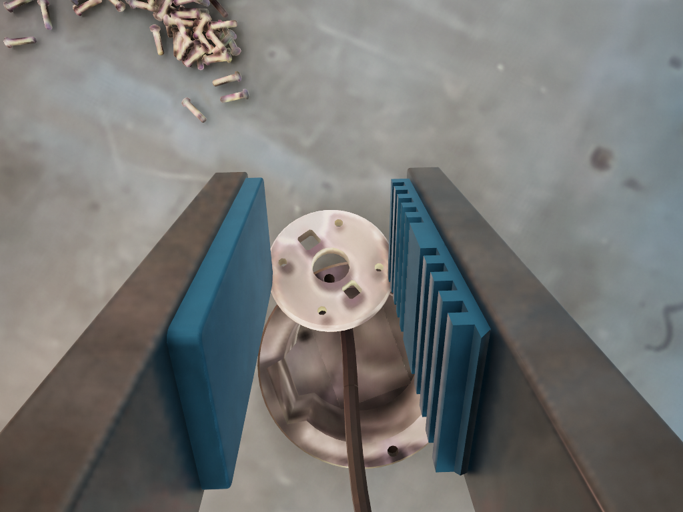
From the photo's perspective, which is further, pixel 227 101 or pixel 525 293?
pixel 227 101

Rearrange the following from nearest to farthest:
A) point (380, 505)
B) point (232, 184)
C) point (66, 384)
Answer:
point (66, 384) → point (232, 184) → point (380, 505)

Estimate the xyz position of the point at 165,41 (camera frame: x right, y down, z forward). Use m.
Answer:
(-0.059, -0.072, 0.151)

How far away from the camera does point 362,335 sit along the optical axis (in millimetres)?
133

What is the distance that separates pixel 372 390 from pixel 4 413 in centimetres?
12.1

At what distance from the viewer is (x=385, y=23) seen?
0.151 m

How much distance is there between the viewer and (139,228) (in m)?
0.150

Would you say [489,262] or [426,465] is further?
[426,465]

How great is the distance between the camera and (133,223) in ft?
0.491

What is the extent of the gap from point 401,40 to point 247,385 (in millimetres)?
131

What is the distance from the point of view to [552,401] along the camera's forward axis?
3.1cm

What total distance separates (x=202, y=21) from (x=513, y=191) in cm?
11.6

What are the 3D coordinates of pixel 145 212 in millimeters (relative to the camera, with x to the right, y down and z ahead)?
(-65, -14, 150)

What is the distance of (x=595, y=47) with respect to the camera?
0.150 m

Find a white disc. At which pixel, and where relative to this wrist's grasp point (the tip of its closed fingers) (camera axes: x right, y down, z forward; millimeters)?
[293, 296], offset (-7, 13, 1)

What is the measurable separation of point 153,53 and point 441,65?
0.314ft

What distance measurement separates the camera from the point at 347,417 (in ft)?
0.332

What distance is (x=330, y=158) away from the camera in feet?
0.491
